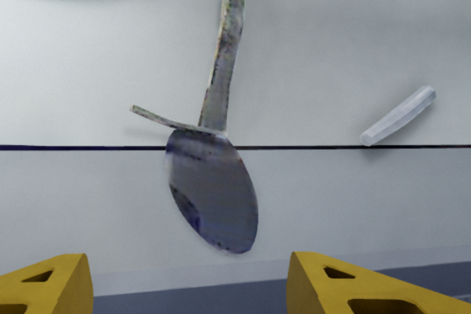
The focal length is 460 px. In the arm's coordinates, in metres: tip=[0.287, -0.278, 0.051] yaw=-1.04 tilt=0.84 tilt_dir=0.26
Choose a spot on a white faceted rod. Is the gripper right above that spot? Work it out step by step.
White faceted rod: pixel (376, 132)
Going straight down, the gripper lands at: (135, 263)
Offset right in the image ≈ 0.096 m
Offset up in the image ≈ 0.051 m
Image right, in the arm's axes = (cos(yaw), sin(yaw)) = (cos(-1.04), sin(-1.04)) = (0.506, -0.862)
Image up, in the arm's axes = (-sin(yaw), cos(yaw)) = (0.862, 0.506)
Move = offset right × image right + offset up × image up = 0.096 × (0.506, -0.862) + 0.051 × (0.862, 0.506) = (0.093, -0.057) m
New position = tip + move = (0.287, -0.278) + (0.093, -0.057) = (0.380, -0.335) m
Length of the move = √(0.093² + (-0.057)²) = 0.109 m
Lined up (within 0.02 m)? 0.109 ≥ 0.02, so no
